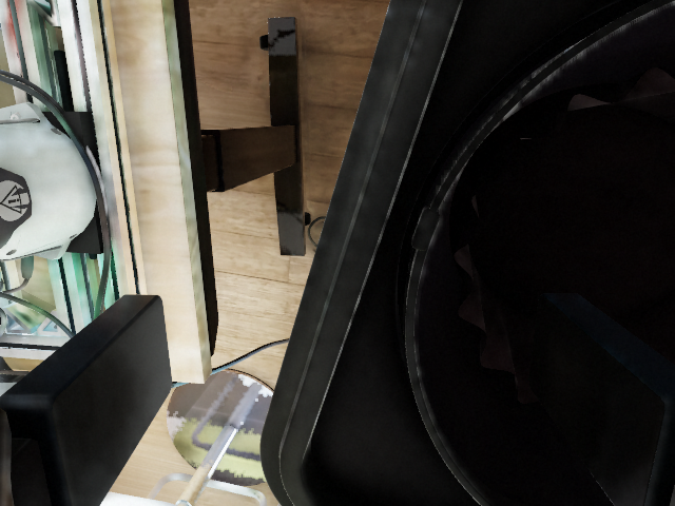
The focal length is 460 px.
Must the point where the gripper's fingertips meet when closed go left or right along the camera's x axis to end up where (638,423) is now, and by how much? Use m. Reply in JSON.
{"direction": "right", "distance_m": 0.037}

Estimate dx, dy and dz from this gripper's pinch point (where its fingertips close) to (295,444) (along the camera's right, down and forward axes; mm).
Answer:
(-13, 30, 9)

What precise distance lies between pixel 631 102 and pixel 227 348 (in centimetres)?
155.8

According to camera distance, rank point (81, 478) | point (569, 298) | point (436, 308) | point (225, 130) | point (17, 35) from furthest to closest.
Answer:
1. point (225, 130)
2. point (17, 35)
3. point (436, 308)
4. point (569, 298)
5. point (81, 478)

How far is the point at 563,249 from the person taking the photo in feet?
0.624

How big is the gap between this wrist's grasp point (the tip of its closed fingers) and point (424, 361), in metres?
0.036

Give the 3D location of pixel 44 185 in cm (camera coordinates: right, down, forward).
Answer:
(-31.0, -7.2, 49.1)

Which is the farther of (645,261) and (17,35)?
(17,35)

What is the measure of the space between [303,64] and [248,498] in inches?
61.17

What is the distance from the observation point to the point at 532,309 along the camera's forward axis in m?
0.200

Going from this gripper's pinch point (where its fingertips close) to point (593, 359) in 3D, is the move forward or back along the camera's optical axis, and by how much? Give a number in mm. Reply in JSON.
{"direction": "back", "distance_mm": 30}

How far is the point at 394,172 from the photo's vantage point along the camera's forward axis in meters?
0.087

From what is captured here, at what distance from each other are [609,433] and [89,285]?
2.243 feet

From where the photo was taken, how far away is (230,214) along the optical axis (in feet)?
4.771

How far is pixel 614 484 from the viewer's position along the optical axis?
0.067 m

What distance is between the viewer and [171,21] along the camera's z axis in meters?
0.555

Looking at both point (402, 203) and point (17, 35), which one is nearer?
point (402, 203)

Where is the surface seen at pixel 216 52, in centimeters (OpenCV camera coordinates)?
(-34.4, -57.2, 132.2)

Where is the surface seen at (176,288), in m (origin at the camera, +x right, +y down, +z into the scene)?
(-0.220, 0.048, 0.633)

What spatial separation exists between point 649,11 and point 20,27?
2.118 ft

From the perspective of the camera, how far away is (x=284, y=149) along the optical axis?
111.3cm

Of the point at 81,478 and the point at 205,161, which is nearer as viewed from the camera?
the point at 81,478

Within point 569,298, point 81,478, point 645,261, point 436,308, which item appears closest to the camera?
point 81,478

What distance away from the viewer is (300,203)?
1280mm

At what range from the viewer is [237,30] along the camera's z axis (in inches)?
50.98

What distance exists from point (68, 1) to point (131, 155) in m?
0.175

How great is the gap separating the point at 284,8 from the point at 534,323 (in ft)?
4.225
